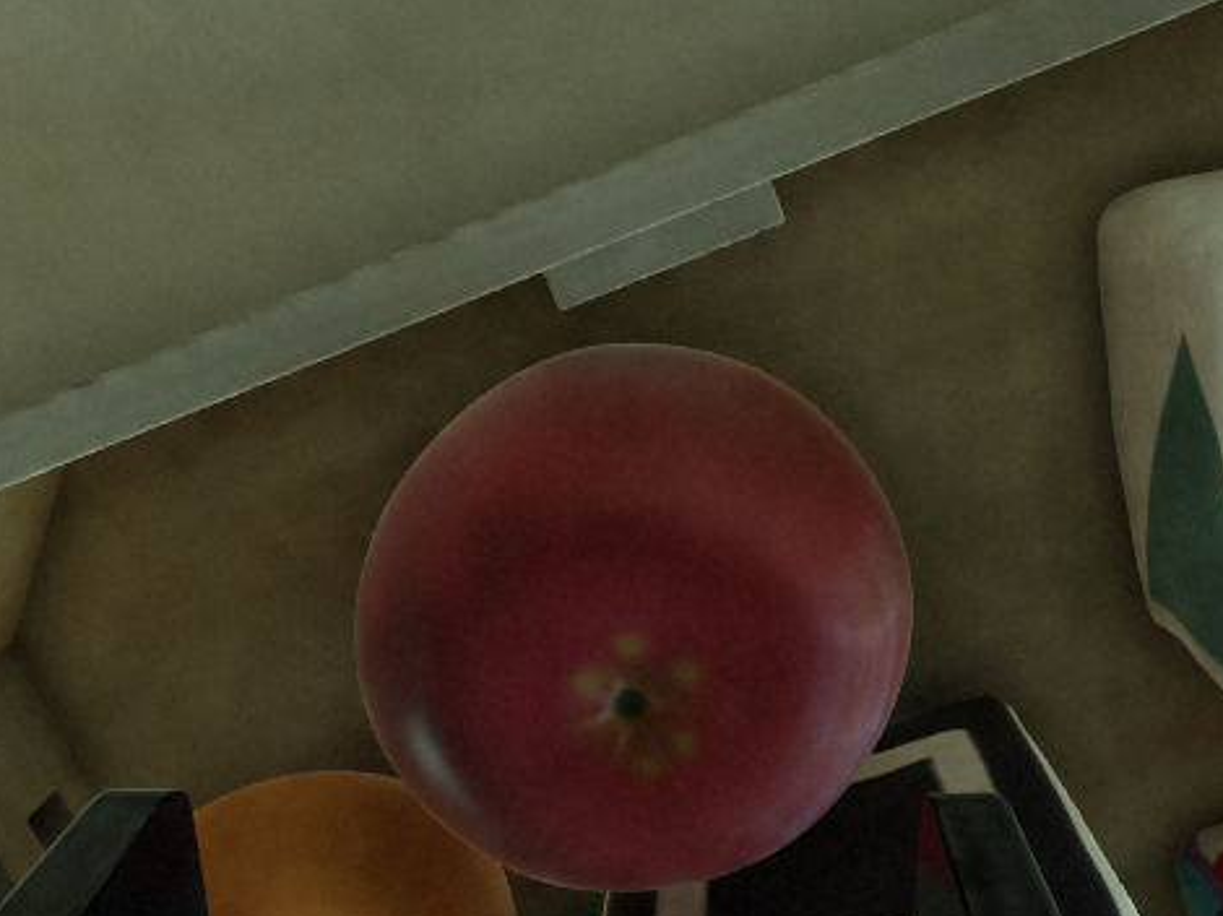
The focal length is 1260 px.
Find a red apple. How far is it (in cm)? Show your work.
Position in the image: (633, 555)
Opposite edges: (436, 819), (832, 422)
Size in pixels = √((832 - 436)² + (819 - 422)²) = 561 px
Physical size ≈ 7.2 cm
Distance from the camera = focal length · physical size / size in pixels = 1260 · 7.2 / 561 = 16.2 cm
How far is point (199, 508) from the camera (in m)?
0.222
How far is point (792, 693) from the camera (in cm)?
15.4
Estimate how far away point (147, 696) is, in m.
0.232
